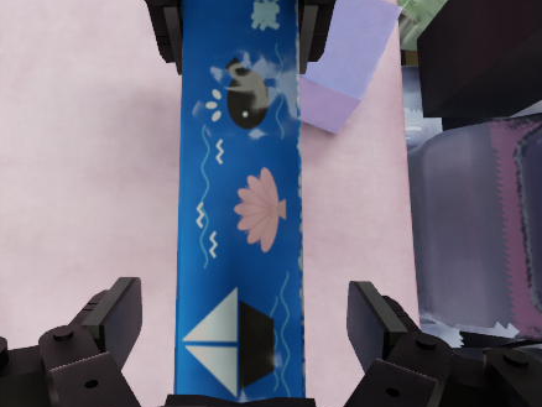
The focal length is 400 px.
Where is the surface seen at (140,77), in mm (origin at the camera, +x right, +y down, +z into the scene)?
(-108, -104, 311)

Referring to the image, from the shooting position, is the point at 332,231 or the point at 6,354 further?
the point at 332,231

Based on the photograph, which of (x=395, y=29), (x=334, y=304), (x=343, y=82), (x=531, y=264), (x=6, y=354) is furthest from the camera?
(x=531, y=264)

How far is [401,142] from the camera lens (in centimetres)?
31.8

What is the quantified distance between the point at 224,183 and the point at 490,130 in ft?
1.50

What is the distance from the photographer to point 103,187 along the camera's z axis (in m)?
0.30

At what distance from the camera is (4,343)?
95mm

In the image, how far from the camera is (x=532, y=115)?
1.559ft

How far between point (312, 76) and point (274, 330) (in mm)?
166

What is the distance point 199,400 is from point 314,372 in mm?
228

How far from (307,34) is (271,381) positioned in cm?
12.9

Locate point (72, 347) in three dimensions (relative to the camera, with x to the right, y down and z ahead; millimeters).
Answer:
(-49, 35, 95)

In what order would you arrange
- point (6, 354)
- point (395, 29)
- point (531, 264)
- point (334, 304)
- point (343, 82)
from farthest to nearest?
point (531, 264)
point (395, 29)
point (334, 304)
point (343, 82)
point (6, 354)

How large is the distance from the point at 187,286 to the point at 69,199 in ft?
0.68

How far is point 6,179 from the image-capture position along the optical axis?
0.29 m

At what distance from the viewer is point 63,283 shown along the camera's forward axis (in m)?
0.29

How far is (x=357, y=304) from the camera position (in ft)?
0.45

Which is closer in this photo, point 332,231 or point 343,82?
point 343,82

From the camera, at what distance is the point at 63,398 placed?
7.1cm

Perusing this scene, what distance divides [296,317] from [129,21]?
0.957ft

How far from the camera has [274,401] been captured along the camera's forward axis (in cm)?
8.4

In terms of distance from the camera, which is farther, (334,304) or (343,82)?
(334,304)

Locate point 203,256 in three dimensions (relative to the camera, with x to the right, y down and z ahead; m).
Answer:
(-0.024, 0.018, 0.137)
